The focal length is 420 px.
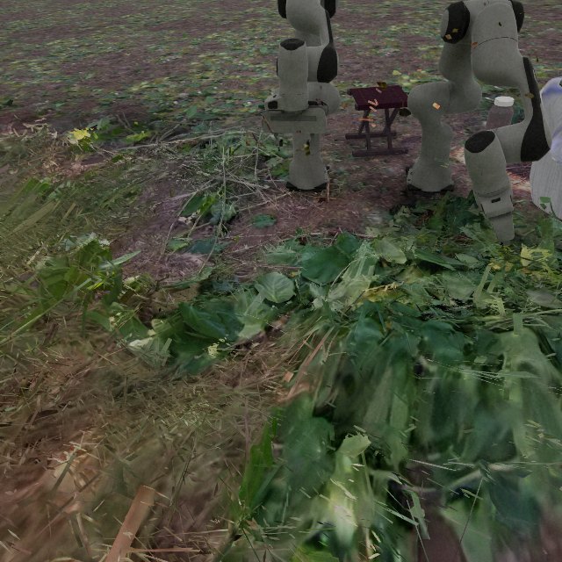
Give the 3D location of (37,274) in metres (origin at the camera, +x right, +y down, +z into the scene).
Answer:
(-0.574, -0.015, 0.990)

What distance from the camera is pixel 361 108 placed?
1.86 metres

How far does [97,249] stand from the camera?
3.734ft

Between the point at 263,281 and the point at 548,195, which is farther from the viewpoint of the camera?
the point at 548,195

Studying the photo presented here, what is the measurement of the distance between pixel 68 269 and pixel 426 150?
129.7 cm

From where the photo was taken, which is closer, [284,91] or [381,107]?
[284,91]

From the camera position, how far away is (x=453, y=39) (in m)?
1.19

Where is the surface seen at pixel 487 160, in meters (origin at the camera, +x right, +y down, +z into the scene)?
(0.495, -0.289, 1.006)

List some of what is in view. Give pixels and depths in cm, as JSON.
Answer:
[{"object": "pale veined leaf", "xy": [283, 292], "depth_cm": 115.3}, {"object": "low folding stool", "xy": [383, 98], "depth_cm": 189.7}, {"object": "large dark leaf", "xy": [210, 329], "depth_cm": 110.8}]

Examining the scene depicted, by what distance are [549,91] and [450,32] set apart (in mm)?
404

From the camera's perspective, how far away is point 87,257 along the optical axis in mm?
1120

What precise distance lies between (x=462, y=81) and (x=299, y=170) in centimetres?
65.5

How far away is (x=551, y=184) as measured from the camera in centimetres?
141.8

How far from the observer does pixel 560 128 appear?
1.22 metres

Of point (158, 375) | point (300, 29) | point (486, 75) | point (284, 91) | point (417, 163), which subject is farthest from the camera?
point (417, 163)

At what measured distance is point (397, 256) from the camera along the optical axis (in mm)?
1217

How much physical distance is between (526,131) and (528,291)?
388 mm

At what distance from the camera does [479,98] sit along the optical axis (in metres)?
1.47
